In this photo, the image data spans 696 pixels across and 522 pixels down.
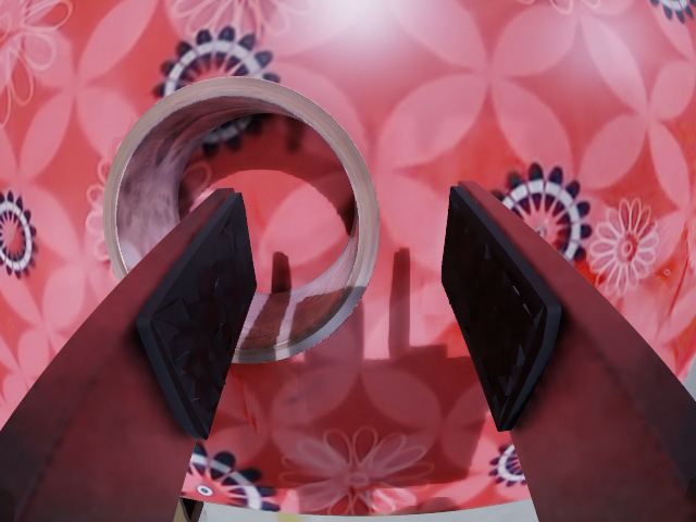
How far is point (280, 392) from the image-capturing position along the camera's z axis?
0.560ft

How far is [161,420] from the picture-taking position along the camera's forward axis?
38 mm

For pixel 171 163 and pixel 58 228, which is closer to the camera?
pixel 171 163

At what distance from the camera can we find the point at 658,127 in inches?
5.12

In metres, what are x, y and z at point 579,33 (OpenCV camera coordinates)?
(0.106, -0.104, 0.119)

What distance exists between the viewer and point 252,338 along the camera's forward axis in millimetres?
116

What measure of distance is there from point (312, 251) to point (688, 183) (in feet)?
0.70

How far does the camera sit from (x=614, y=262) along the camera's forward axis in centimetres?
15.2

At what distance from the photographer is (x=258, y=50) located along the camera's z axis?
0.12 metres

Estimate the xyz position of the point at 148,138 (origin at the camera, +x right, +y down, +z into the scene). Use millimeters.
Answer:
(-59, -36, 92)

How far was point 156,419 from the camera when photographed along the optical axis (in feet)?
0.12

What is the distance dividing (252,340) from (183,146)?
7.6 cm

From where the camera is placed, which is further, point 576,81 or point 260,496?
point 260,496

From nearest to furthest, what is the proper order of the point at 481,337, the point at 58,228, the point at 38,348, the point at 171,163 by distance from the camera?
the point at 481,337 → the point at 171,163 → the point at 58,228 → the point at 38,348

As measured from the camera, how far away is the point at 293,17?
121 mm

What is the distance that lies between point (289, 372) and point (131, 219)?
0.10m

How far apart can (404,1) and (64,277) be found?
0.691ft
